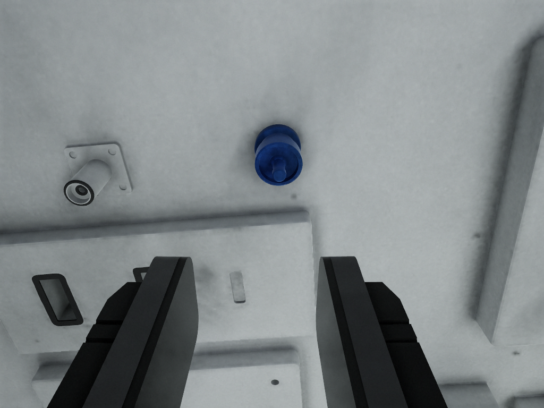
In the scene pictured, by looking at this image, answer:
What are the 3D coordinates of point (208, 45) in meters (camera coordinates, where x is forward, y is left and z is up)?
(0.113, 0.018, 0.044)

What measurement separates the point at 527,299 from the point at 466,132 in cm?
6.3

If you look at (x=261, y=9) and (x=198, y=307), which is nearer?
(x=261, y=9)

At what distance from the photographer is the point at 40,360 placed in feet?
0.57

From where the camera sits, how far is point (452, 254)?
147 millimetres

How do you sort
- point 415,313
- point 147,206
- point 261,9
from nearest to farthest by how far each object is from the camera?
point 261,9, point 147,206, point 415,313

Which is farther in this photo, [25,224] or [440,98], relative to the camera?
[25,224]

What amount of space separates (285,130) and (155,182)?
0.05 meters

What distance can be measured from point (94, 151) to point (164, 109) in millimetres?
26

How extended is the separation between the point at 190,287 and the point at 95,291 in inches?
3.02

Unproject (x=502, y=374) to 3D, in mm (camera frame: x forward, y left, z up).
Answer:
(178, -101, -75)

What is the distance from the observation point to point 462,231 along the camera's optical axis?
14.2 centimetres

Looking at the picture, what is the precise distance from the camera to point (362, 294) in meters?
0.07

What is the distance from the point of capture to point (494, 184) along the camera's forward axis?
134mm

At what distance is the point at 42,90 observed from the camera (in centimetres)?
11.8

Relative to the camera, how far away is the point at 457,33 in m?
0.11

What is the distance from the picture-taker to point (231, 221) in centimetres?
13.4

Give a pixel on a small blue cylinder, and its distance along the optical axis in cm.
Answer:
[272,147], 11.3 cm
